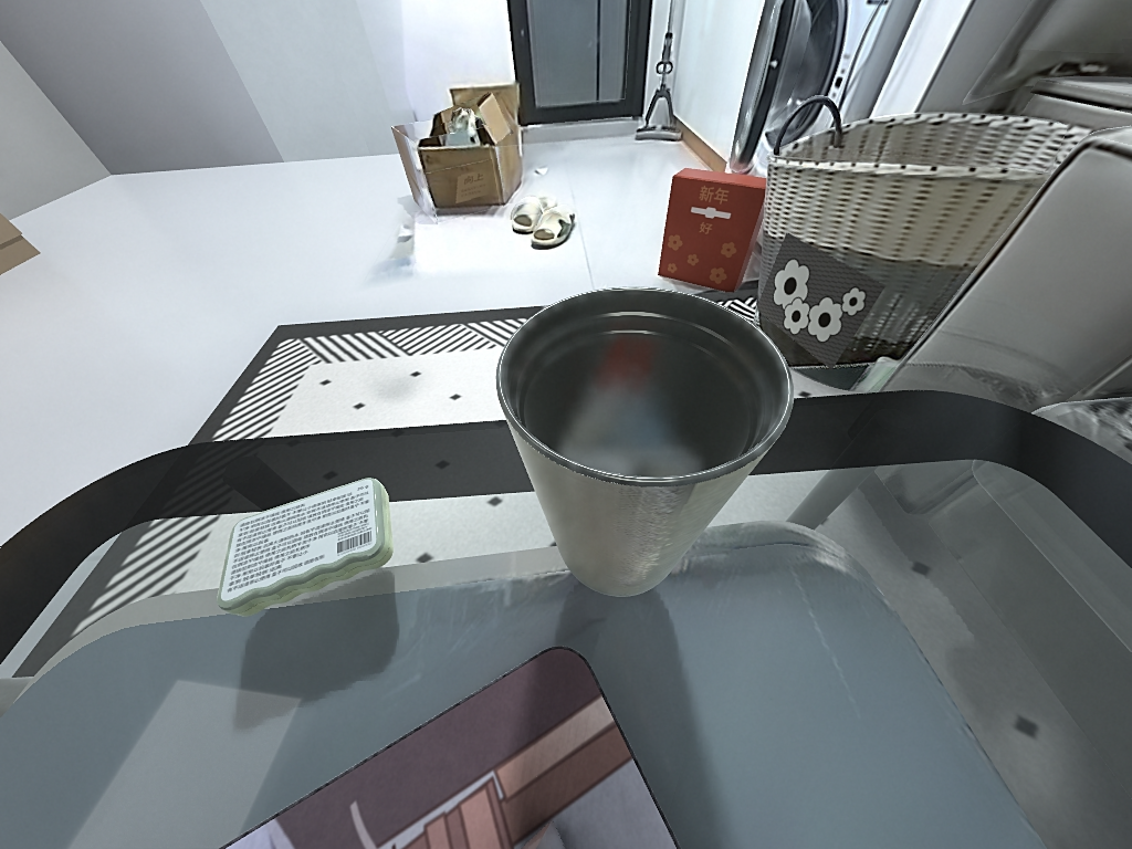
Q1. distance camera the pale green case @ (321, 531)
A) 14.5 cm
B) 20.4 cm
C) 10.3 cm
A1. B)

Q2. For the tumbler @ (585, 359), is its width over 20 cm?
A) Yes
B) No
A2. B)

Q3. Identify whichever of the red gift box @ (720, 226) and the cream slipper @ (563, 221) lies farther from the camera.
A) the red gift box
B) the cream slipper
A3. B)

